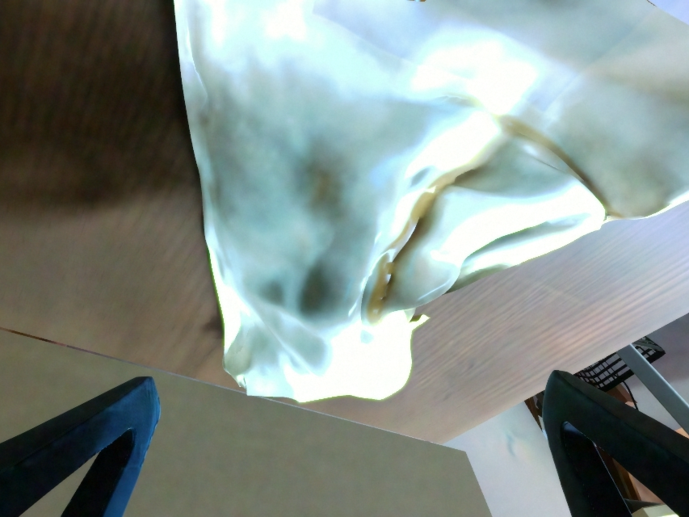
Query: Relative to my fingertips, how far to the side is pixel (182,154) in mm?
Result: 63 millimeters left
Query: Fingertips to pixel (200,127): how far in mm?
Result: approximately 104 millimeters
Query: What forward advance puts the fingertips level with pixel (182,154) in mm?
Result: approximately 64 millimeters
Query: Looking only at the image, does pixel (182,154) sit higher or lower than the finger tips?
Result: higher
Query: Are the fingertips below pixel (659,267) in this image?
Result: yes
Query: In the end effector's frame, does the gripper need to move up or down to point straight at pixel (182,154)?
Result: up
